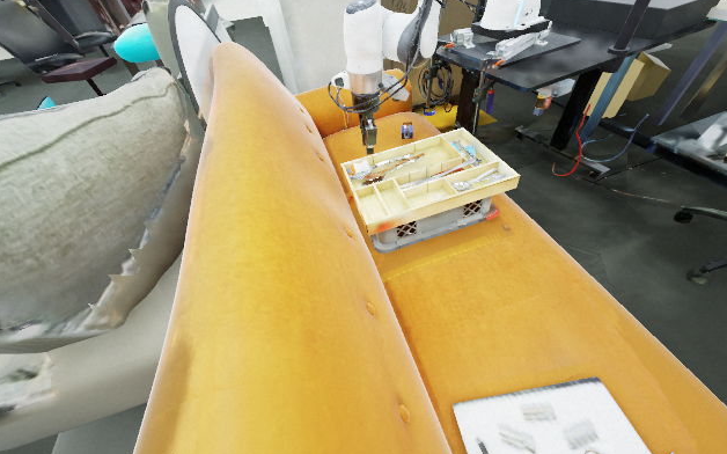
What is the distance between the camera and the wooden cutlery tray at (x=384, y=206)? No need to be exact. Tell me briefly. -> Looks like 30 inches.
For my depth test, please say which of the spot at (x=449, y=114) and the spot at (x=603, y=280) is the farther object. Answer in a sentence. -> That's the spot at (x=449, y=114).
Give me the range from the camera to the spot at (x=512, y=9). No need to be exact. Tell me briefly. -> Somewhere near 37 inches.
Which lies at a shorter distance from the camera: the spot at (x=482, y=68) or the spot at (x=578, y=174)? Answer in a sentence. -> The closer one is the spot at (x=482, y=68).
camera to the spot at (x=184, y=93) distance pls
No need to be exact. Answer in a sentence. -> Its depth is about 32 inches.
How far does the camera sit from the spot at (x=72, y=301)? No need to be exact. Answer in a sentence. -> It's 18 inches away.
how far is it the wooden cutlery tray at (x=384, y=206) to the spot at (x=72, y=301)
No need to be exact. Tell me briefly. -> 25 inches or so.
